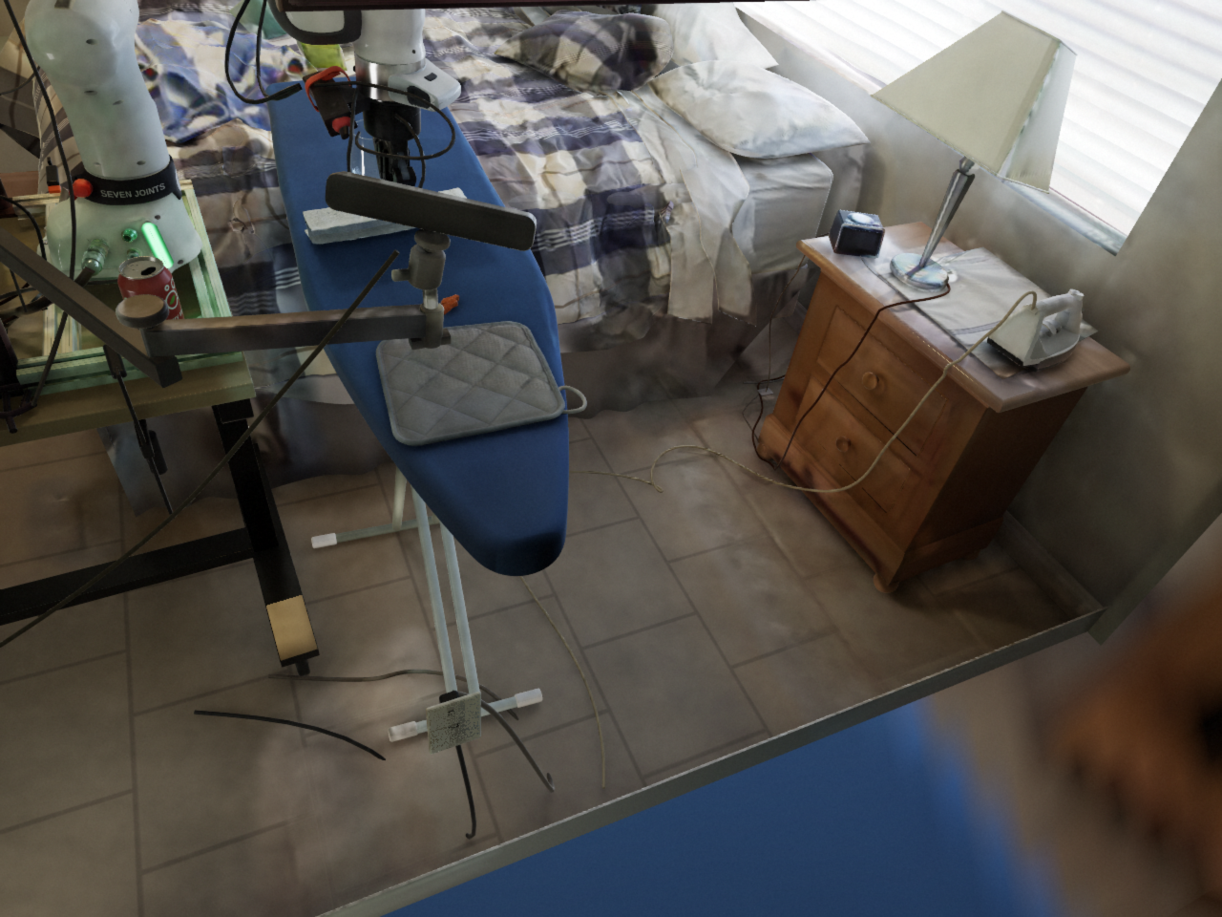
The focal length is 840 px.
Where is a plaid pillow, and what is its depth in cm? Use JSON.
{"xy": [571, 52], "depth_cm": 232.7}
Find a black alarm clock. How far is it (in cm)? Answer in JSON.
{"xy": [844, 229], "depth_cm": 189.5}
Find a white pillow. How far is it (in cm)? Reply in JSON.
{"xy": [734, 107], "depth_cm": 212.0}
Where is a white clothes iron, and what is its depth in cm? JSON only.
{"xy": [1050, 342], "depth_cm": 166.7}
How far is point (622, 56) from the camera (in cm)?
228.2
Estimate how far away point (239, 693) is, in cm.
170.3
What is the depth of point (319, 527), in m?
2.034
